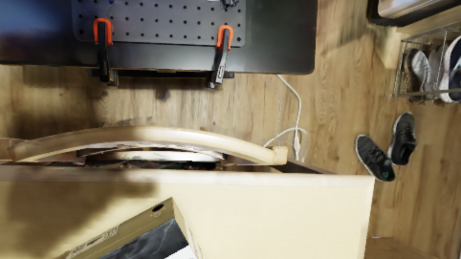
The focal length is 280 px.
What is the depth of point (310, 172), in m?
0.796
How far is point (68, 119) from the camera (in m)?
1.221
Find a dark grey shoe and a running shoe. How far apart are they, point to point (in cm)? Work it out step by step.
Dark grey shoe: at (403, 128), depth ~ 148.5 cm
Running shoe: at (454, 72), depth ~ 123.0 cm
Offset across the image ~ 23.7 cm
Depth offset = 148.5 - 123.0 = 25.5 cm
Distance = sqrt(offset across the image**2 + depth offset**2) = sqrt(23.7**2 + 25.5**2) = 34.8 cm
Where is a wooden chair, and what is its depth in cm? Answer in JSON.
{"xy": [51, 151], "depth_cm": 41.7}
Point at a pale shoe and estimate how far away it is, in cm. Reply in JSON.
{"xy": [425, 78], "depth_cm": 139.7}
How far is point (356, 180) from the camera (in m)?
0.641
